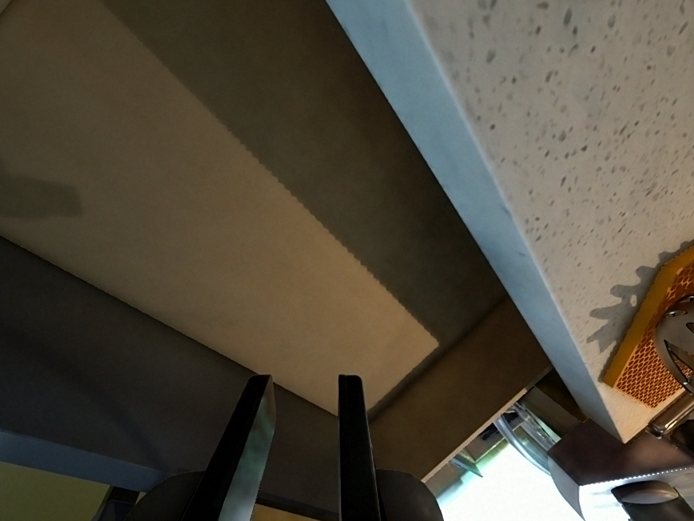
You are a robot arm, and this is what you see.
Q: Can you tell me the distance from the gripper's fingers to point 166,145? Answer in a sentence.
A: The Euclidean distance from the gripper fingertips to point 166,145 is 25.2 cm.
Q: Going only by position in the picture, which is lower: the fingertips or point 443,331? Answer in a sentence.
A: In the picture, the fingertips appear lower than point 443,331.
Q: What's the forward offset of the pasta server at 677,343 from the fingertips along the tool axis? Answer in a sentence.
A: The along-axis distance from the fingertips to the pasta server works out to 5.9 cm.
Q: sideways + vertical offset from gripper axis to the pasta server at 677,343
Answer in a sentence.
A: The in-plane displacement from the gripper axis to the pasta server at 677,343 amounts to 21.2 cm to the right and 2.2 cm down.
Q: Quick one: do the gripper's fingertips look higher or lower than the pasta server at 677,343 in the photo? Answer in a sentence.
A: The gripper's fingertips are lower in the photo.
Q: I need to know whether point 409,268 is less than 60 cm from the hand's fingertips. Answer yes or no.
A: Yes.
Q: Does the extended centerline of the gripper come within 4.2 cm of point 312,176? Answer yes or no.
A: No.
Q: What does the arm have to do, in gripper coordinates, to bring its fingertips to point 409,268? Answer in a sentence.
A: The hand-frame displacement from the fingertips to point 409,268 is 11.3 cm to the right, 4.3 cm down and 25.6 cm forward.
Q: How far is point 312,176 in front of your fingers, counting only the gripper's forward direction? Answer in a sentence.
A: The forward distance from the fingertips along the gripper's axis to point 312,176 is 21.6 cm.
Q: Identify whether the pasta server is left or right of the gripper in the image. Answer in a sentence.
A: In the photo, the pasta server is found to the right of the gripper.
